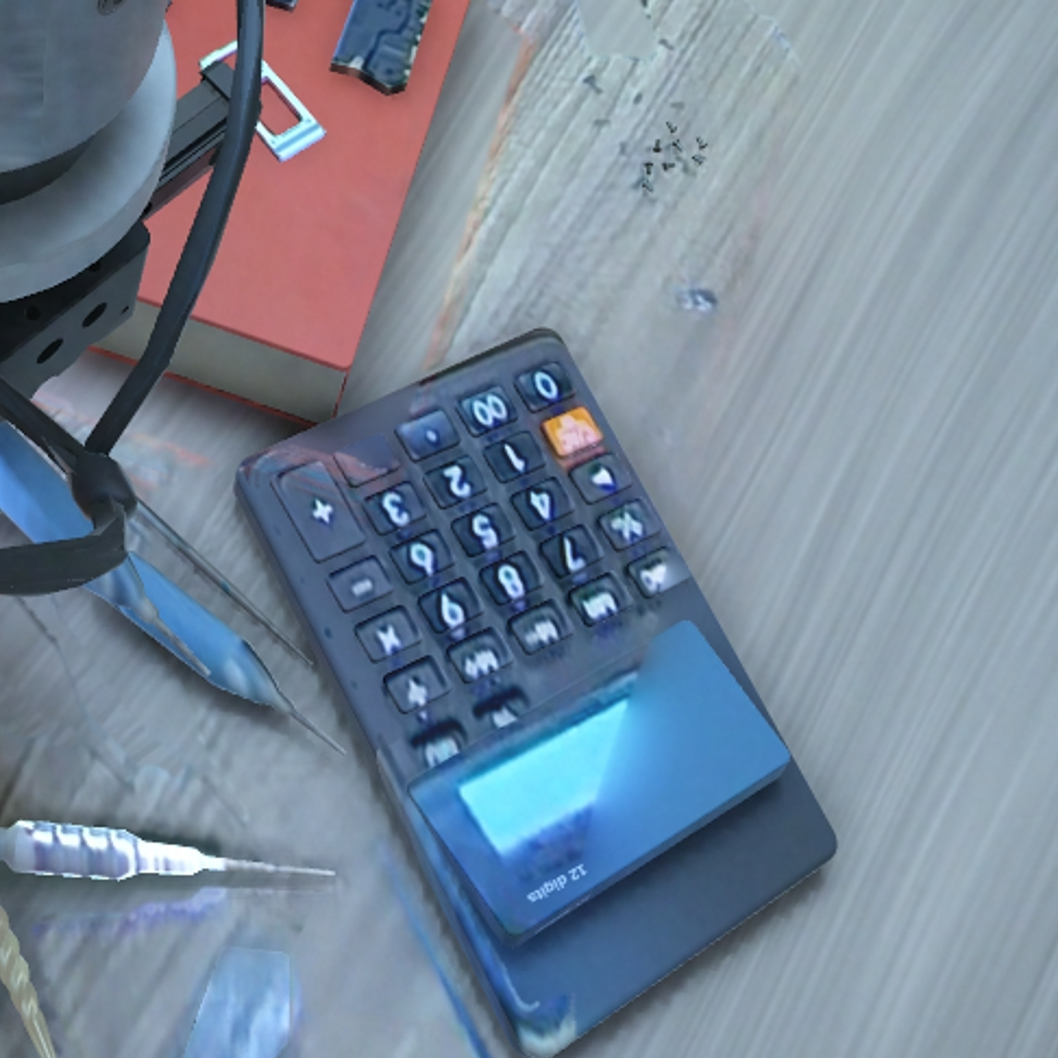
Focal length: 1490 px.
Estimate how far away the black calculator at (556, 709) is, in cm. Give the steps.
Physical size: about 16.6 cm
Edges: (396, 389), (684, 962)
Size in the image = sqrt((684 - 396)^2 + (962 - 389)^2) = 641 px
Distance from the camera = focal length * physical size / size in the image = 1490 * 16.6 / 641 = 38.6 cm
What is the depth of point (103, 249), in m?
0.21
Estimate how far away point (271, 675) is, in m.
0.38
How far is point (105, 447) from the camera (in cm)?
22.5
